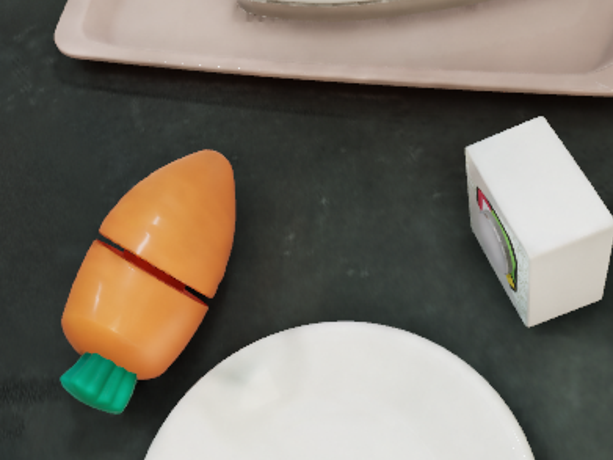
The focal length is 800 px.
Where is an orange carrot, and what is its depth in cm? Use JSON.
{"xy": [112, 333], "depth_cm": 20.2}
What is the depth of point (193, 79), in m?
0.287
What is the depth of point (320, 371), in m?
0.212
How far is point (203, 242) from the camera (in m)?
0.217
